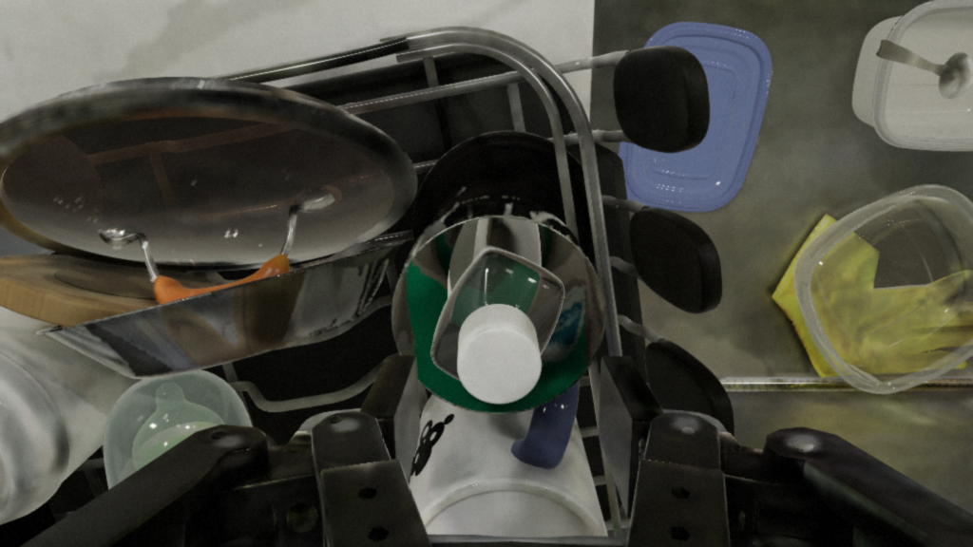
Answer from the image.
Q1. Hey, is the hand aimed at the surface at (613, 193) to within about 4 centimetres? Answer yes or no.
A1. no

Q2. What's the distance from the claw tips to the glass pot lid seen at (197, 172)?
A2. 12.4 centimetres

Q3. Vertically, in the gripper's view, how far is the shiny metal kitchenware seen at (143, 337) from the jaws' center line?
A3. 0.2 centimetres up

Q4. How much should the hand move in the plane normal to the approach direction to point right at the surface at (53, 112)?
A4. 12.1 centimetres left, 7.0 centimetres up

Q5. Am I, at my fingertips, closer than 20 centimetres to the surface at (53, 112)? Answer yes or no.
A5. yes

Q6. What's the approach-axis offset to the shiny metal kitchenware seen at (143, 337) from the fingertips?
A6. 4.0 centimetres

